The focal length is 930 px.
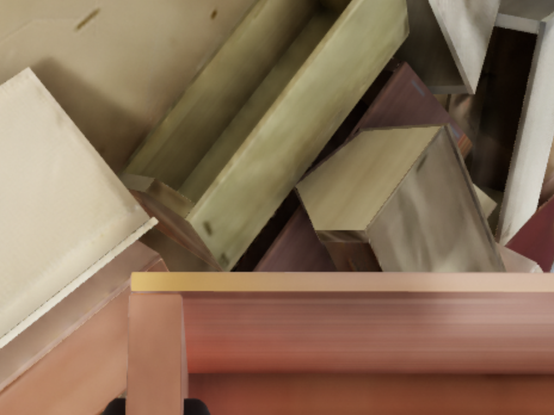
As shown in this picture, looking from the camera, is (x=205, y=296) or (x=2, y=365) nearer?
(x=205, y=296)

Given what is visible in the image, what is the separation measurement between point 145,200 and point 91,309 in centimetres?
4.4

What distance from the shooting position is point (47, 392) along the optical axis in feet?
0.970

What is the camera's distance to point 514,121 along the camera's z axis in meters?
0.508

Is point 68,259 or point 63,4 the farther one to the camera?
point 63,4

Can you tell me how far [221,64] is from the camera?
0.357m

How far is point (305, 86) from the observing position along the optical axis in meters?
0.319

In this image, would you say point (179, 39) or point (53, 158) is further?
point (179, 39)

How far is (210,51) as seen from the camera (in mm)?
355

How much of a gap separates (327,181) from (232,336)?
0.732ft

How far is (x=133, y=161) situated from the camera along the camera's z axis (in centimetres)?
34.3

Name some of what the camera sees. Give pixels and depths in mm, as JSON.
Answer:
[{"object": "green brown box", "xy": [174, 174], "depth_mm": 361}]

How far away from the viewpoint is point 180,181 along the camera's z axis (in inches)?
14.36

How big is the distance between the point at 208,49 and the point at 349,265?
10.5 centimetres

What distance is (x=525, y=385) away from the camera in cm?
16.8

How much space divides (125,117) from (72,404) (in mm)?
105

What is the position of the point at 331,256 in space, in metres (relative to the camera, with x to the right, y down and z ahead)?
(0.022, 0.020, 0.379)

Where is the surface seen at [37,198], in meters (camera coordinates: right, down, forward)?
(-0.071, -0.003, 0.270)
